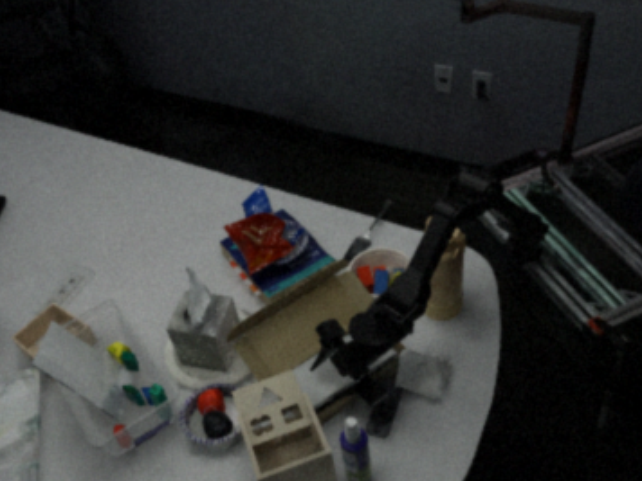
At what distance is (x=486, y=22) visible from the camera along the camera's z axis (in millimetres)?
2709

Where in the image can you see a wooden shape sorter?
(282,471)

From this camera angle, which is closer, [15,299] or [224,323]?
[224,323]

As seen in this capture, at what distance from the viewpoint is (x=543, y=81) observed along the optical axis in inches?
108.64

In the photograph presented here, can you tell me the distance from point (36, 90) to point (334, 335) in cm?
190.7

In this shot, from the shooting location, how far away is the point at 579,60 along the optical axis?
1763 mm

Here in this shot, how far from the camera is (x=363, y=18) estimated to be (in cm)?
293.7

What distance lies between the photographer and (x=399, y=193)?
3.196m

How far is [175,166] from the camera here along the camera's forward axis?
2.228 metres

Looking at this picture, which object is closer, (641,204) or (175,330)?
(175,330)

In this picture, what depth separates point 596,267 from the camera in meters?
1.776

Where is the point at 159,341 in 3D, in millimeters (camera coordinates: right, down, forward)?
(-372, 233, 1772)

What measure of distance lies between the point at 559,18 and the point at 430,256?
675mm

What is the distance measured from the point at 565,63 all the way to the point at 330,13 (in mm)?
892

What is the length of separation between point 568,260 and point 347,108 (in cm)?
169.9

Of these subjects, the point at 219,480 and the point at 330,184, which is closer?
the point at 219,480

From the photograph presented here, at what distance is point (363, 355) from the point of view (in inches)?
57.72

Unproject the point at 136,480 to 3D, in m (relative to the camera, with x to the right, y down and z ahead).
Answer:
(-0.369, 0.479, 1.524)
